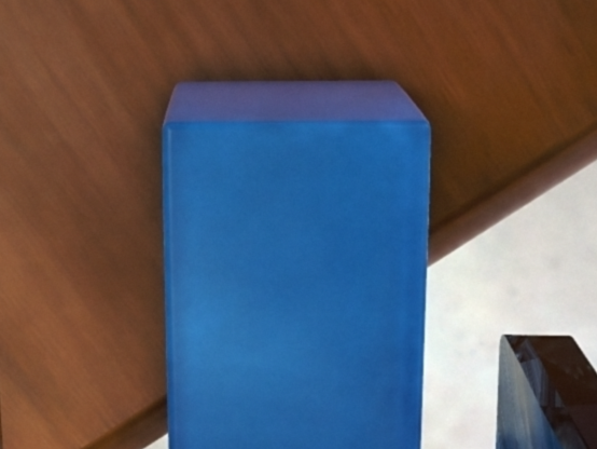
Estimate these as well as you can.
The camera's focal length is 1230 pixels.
Is the blue arch block near [264, 300] or is point [491, 58] the farther one from the camera?
Point [491, 58].
Is point [137, 140] or is point [375, 391] the farther one from the camera?
Point [137, 140].
Is point [595, 113] or is point [368, 365] the farther one from the camera?
Point [595, 113].
Estimate how far from the lens point [502, 383] is.
128 millimetres.
For this image, determine the depth of point [171, 159].
132 millimetres.
What's the length of the vector from point [375, 391] to point [502, 383]?
18 millimetres.
